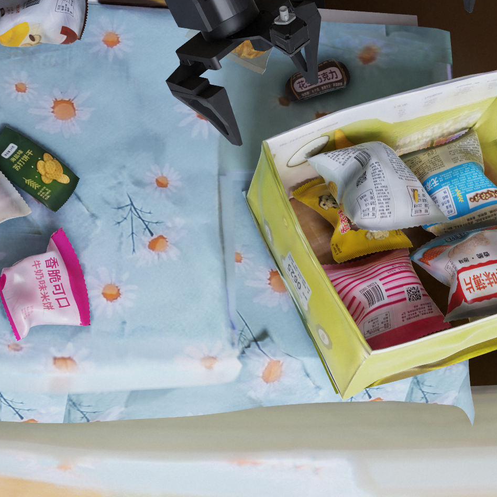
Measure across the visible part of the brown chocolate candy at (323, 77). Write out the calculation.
Real span ≈ 7.8 cm
Edges: (284, 88), (348, 71)
Apparent span = √((348 - 284)² + (88 - 71)²) = 66 px
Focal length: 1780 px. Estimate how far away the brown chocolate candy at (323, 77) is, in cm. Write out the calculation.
Depth = focal length · real span / apparent span = 1780 · 7.8 / 66 = 210.4 cm
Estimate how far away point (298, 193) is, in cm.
187.8
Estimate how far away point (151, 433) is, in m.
1.92
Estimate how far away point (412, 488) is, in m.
1.95
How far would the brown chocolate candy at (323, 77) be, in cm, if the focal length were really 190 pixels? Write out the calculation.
Depth = focal length · real span / apparent span = 190 · 7.8 / 66 = 22.5 cm
